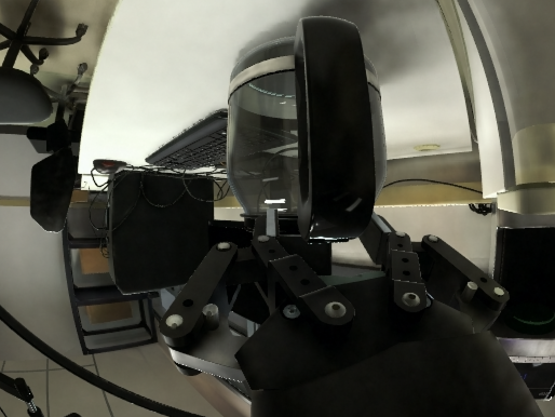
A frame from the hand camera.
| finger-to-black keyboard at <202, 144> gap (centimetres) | 34.9 |
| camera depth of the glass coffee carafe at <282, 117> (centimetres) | 16.6 |
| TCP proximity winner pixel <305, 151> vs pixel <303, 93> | pixel <305, 151> |
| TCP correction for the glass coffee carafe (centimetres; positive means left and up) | [2.4, 6.5] |
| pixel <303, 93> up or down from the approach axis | up |
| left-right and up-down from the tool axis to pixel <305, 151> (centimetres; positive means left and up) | [1.0, 4.4] |
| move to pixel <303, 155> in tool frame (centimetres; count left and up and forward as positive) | [1.1, 4.2, 0.8] |
